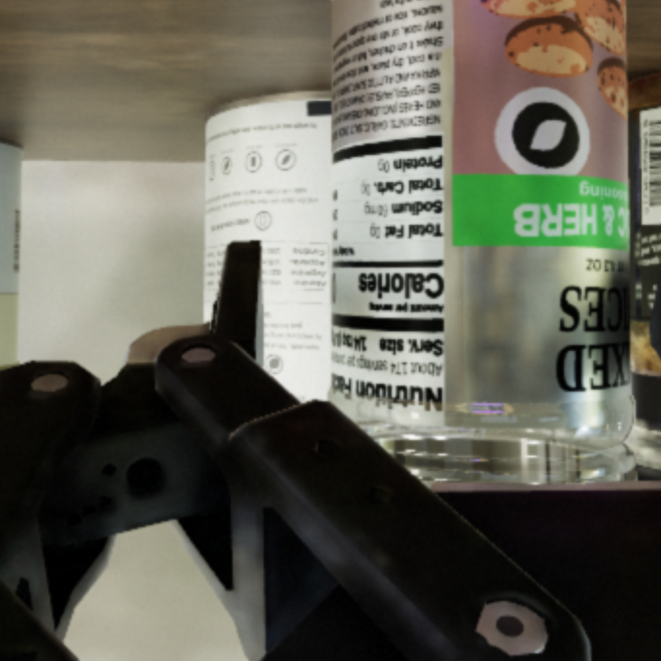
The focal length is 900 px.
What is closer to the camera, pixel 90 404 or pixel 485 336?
pixel 90 404

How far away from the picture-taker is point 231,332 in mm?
127

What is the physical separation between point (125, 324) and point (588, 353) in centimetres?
42.6

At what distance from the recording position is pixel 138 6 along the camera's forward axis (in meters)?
0.193

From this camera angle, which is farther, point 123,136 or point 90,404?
point 123,136

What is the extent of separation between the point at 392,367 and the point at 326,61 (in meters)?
0.124

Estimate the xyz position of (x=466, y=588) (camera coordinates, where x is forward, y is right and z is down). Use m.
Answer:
(0.077, 0.011, 0.021)

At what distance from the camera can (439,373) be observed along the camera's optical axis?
5.60 inches

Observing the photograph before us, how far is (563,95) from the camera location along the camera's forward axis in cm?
14.0

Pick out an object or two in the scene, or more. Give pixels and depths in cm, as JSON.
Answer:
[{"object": "spice jar", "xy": [501, 245], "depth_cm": 14.0}]

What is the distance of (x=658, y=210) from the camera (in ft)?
0.823

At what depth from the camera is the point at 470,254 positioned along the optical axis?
0.140 metres

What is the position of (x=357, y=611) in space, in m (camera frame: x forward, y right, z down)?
(0.084, 0.002, 0.025)

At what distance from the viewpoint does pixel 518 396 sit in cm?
14.1

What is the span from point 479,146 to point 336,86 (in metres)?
0.033

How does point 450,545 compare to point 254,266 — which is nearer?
point 450,545

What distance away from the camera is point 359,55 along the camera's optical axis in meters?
0.150

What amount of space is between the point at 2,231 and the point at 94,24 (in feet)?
0.578
